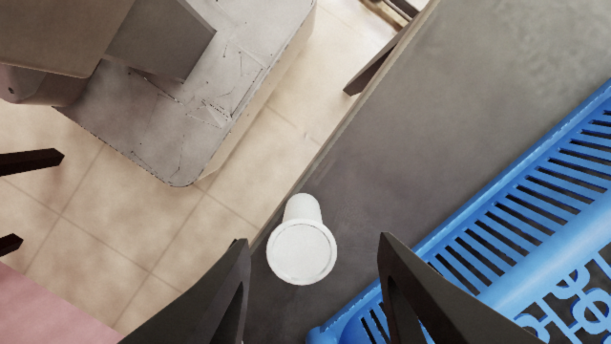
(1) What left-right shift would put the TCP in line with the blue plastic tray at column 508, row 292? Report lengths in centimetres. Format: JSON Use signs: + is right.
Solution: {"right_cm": 9.4}
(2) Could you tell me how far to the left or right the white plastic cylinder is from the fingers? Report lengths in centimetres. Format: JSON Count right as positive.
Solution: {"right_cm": -0.4}
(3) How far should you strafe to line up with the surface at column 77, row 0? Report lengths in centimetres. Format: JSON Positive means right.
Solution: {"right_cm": -19.7}
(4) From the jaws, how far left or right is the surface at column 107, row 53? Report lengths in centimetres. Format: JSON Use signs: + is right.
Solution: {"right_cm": -23.5}
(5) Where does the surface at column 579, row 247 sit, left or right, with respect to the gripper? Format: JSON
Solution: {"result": "right"}
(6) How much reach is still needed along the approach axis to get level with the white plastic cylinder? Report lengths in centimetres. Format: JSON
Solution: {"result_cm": 1.4}
